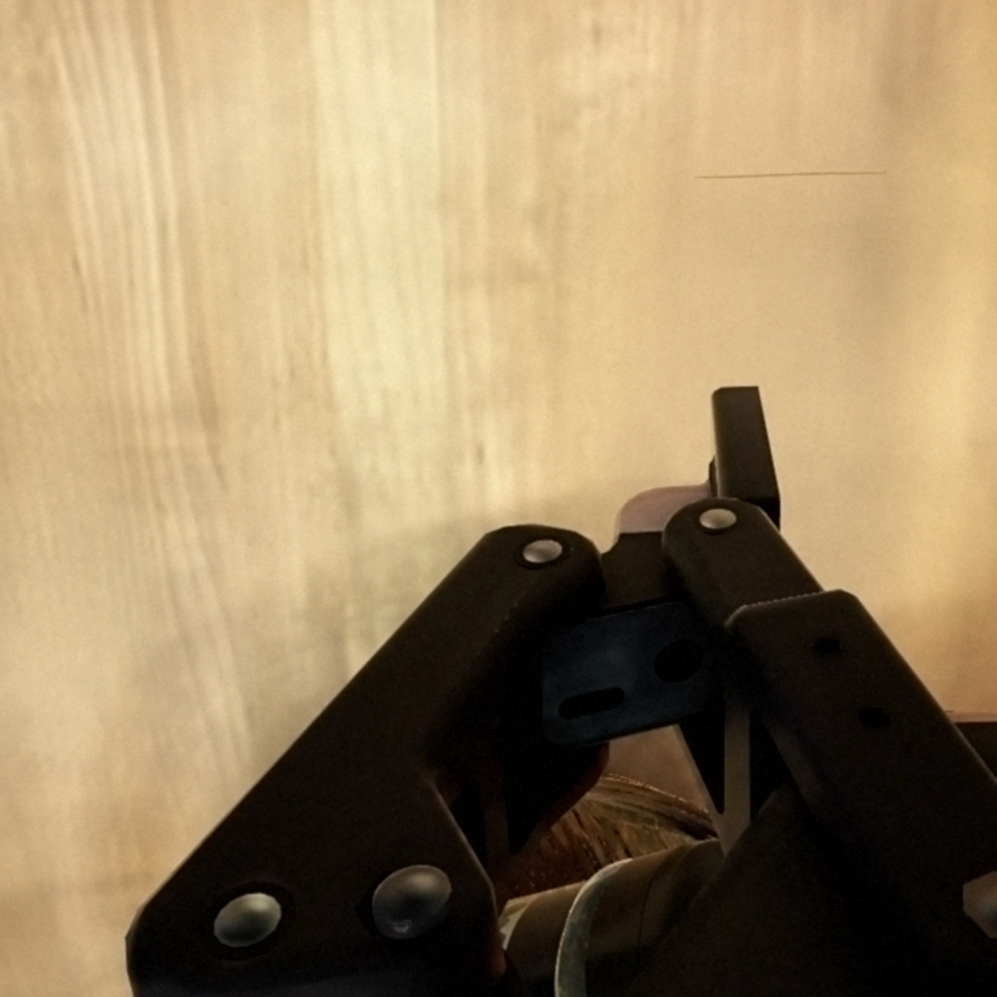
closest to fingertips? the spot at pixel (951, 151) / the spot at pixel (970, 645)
the spot at pixel (951, 151)
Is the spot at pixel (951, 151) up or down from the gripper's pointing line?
up
